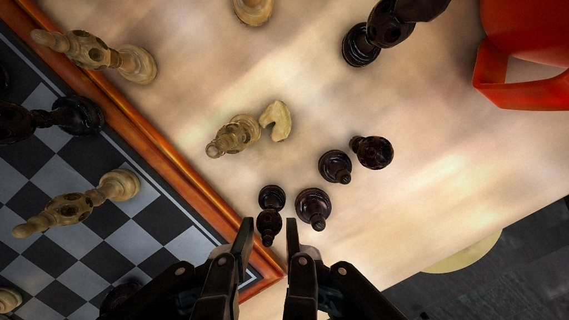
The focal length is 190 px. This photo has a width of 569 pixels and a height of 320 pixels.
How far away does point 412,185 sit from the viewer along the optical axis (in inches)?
7.34

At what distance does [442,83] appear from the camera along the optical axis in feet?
0.525

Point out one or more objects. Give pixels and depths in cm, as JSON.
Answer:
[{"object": "black pawn", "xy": [315, 201], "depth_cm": 17.7}]

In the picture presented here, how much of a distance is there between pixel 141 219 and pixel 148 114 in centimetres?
9.7

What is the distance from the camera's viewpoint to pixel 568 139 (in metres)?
0.174

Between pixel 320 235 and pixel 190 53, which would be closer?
pixel 190 53

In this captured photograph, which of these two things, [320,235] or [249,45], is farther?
[320,235]

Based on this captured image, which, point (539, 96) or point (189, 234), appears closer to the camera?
point (539, 96)

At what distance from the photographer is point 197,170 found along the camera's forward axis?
7.14 inches

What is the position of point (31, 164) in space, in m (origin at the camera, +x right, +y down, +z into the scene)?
(-0.215, 0.004, 0.159)

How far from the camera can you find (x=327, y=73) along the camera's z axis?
15.8cm

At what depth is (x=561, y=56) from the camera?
0.375 feet

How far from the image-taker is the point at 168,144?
0.171m

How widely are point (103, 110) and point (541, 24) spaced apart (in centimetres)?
29.6

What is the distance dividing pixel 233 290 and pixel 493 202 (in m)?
0.262

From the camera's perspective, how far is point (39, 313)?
0.207 meters

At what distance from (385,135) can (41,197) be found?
0.316 meters

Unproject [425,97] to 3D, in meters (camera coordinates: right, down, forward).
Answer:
(0.124, -0.055, 0.163)
